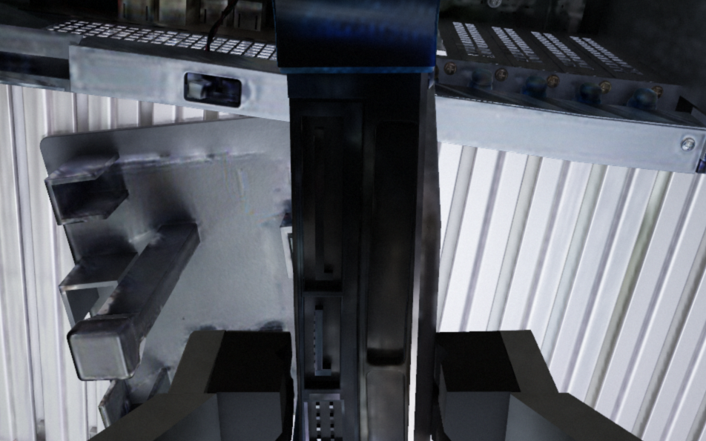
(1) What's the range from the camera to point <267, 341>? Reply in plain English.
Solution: Depth: 10.2 centimetres.
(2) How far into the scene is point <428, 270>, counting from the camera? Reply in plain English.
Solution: Maybe 9.6 centimetres.
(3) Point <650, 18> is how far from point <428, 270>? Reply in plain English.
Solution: 27.5 centimetres
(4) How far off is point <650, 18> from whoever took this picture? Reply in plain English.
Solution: The camera is 32.1 centimetres from point <650, 18>.
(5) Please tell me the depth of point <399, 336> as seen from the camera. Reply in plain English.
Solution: That's 9.7 centimetres.
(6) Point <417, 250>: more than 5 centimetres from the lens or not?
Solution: Yes
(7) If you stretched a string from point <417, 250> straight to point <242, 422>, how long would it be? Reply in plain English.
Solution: ~3.2 centimetres
